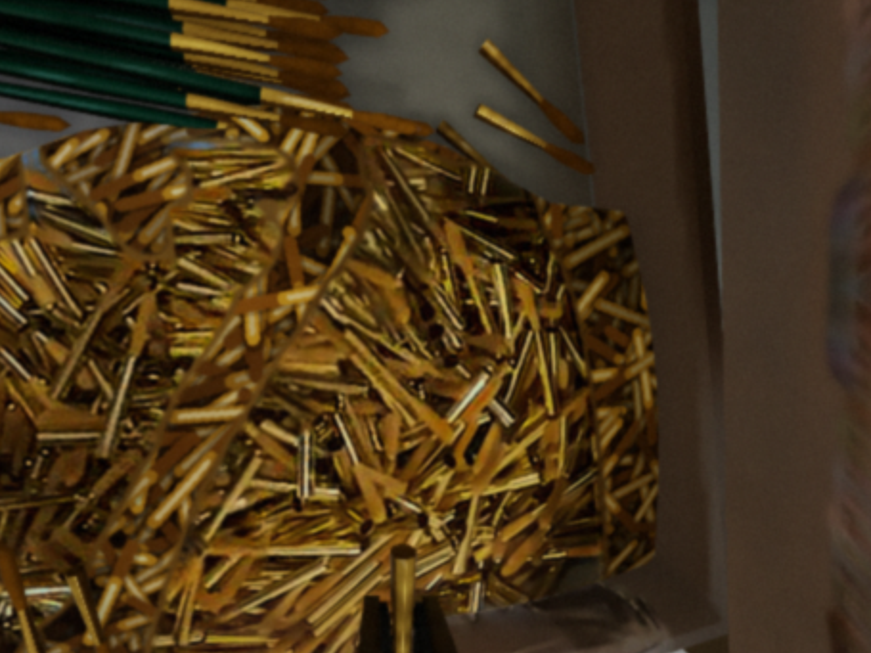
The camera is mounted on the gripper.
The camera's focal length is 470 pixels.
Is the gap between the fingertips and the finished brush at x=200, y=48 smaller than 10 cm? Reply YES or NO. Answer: NO
